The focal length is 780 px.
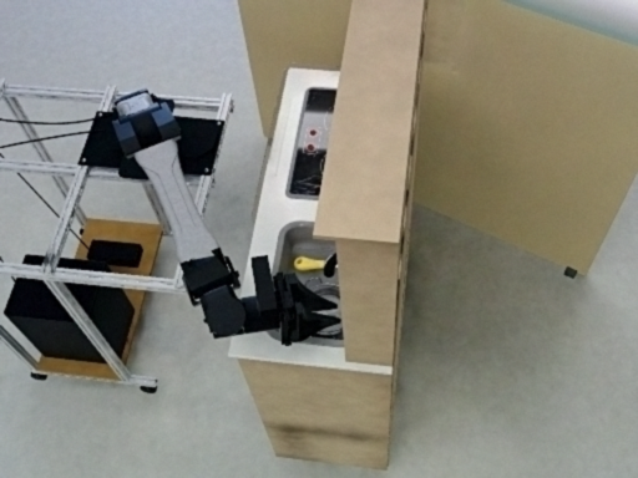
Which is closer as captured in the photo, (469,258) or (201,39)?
(469,258)

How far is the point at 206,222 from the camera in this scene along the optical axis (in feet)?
7.54

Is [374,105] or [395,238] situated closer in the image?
[395,238]

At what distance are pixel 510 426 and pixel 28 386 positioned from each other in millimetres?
1251

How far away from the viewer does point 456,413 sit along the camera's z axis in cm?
196.1

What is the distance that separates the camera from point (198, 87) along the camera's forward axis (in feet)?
8.42

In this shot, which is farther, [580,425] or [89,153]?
[580,425]

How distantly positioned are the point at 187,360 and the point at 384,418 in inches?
27.87

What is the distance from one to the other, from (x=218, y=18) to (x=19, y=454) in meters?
1.57

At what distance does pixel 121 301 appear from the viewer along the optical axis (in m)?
1.96

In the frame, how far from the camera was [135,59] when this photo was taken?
2651 millimetres

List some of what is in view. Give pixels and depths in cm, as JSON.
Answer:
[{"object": "knife", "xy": [302, 263], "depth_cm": 148.0}]

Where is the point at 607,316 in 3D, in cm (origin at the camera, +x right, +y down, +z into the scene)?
(76.2, 20.6, 206.9)

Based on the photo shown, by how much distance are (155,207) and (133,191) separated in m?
0.31

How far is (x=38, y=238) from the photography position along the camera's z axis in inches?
90.72

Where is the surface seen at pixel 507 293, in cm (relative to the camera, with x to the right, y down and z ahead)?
(51.2, 14.7, 212.2)

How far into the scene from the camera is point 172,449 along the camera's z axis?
6.422ft

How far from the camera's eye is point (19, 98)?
8.498 feet
